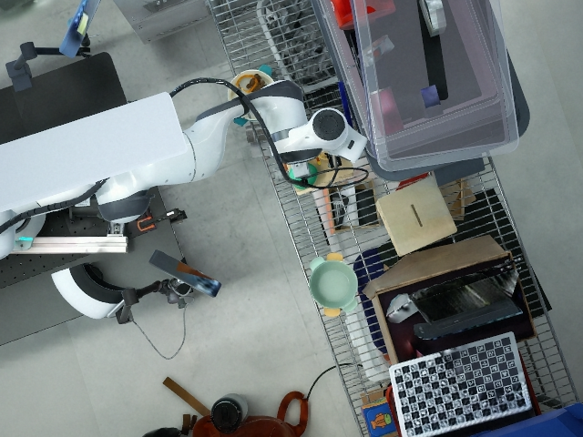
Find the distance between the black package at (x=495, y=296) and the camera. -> 11.2 ft.
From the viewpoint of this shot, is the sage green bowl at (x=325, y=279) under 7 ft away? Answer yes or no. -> No.
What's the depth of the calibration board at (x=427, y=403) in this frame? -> 11.1 ft.
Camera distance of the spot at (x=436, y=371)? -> 11.2 ft.
